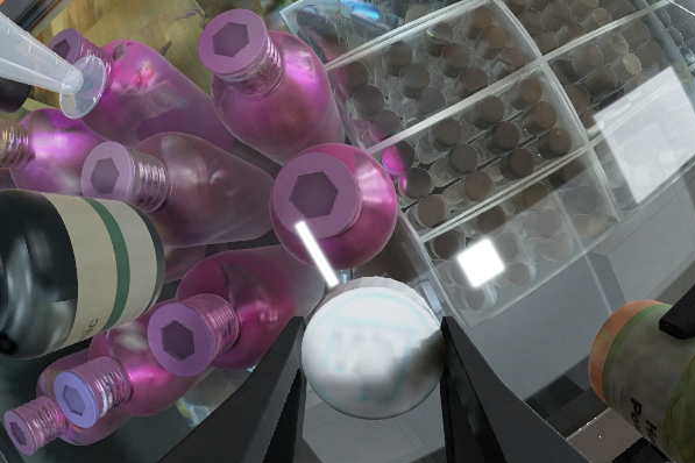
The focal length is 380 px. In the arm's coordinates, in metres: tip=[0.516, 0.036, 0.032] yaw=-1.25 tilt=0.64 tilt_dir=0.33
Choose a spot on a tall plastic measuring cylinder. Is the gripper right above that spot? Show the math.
Tall plastic measuring cylinder: pixel (76, 100)
Going straight down, the gripper lands at: (373, 310)
Offset right in the image ≈ -0.140 m
Offset up in the image ≈ 0.090 m
Image right, in the arm's axes = (cos(yaw), sin(yaw)) = (cos(-1.25), sin(-1.25)) = (0.315, -0.949)
Image up, in the arm's axes = (-sin(yaw), cos(yaw)) = (0.949, 0.315)
Move = offset right · image right + offset up · image up = -0.140 · (0.315, -0.949) + 0.090 · (0.949, 0.315) = (0.041, 0.161) m
Goal = tip + move = (0.516, 0.036) + (0.041, 0.161) = (0.557, 0.197) m
Distance to move = √(0.041² + 0.161²) = 0.166 m
Lined up (within 0.02 m)? 0.166 ≥ 0.02, so no
